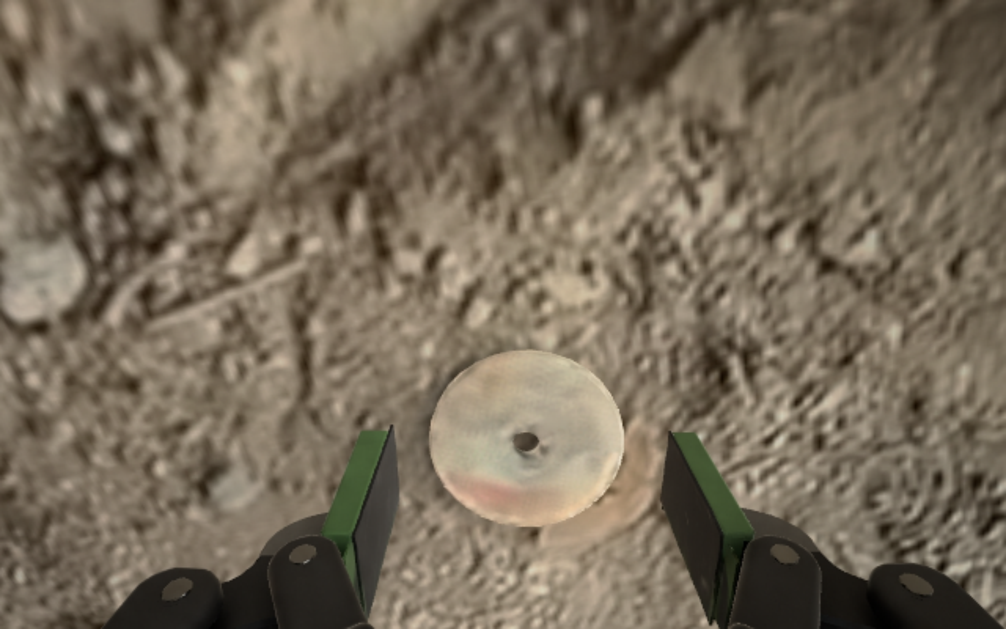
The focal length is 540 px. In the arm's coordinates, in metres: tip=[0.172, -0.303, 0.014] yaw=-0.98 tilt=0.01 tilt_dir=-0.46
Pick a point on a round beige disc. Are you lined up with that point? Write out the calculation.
Round beige disc: at (467, 445)
Where the gripper would land: (527, 430)
Gap right in the image ≈ -0.017 m
Gap up in the image ≈ -0.005 m
Image right, in the arm's axes = (cos(yaw), sin(yaw)) = (cos(-0.98), sin(-0.98)) = (0.557, -0.830)
Image up, in the arm's axes = (-sin(yaw), cos(yaw)) = (0.830, 0.557)
Move = gap right × image right + gap up × image up = -0.017 × (0.557, -0.830) + (-0.005) × (0.830, 0.557) = (-0.014, 0.011) m
Goal = tip + move = (0.172, -0.303) + (-0.014, 0.011) = (0.158, -0.292) m
Distance to move = √((-0.014)² + 0.011²) = 0.018 m
Lined up (within 0.02 m)? 0.018 < 0.02, so yes
